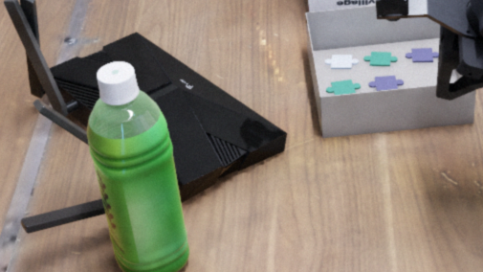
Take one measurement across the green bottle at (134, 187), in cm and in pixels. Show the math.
Physical span ≈ 6.7 cm
Opposite edges: (101, 196), (176, 178)
Span in the image = √((176 − 101)² + (196 − 178)²) = 77 px
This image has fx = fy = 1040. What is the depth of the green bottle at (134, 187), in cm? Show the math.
Depth = focal length × physical span ÷ span in the image = 1040 × 6.7 ÷ 77 = 90.5 cm
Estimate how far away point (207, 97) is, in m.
1.07
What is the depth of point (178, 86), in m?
1.08
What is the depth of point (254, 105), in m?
1.10
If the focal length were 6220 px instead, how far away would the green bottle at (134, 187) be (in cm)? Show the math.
Depth = focal length × physical span ÷ span in the image = 6220 × 6.7 ÷ 77 = 541.2 cm
